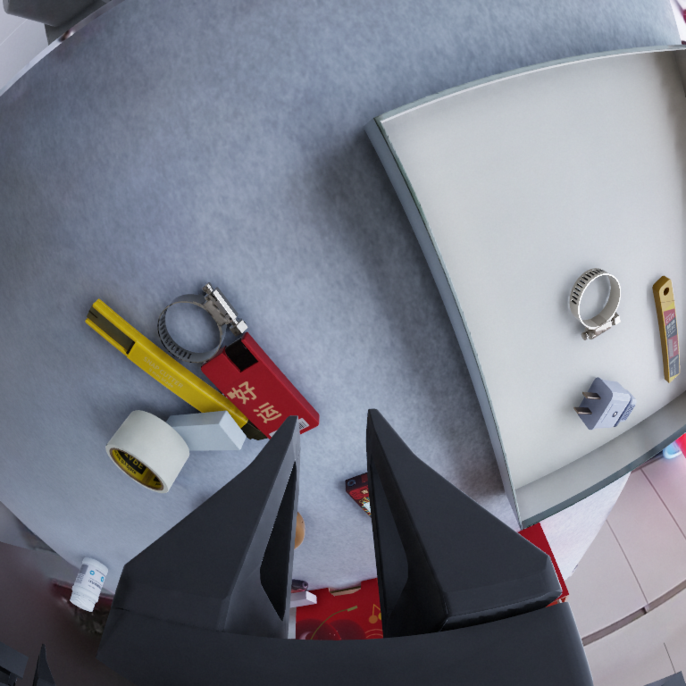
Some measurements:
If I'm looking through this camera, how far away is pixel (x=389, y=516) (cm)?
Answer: 9.2 cm.
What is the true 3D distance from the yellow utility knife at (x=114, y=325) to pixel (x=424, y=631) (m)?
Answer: 0.194 m.
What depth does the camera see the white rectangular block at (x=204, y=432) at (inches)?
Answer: 7.5 in.
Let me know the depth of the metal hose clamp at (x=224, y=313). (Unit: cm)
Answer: 16.4 cm.
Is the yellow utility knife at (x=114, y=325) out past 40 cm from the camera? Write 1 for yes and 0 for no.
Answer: 0
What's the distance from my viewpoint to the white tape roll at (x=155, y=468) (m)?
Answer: 0.175 m.
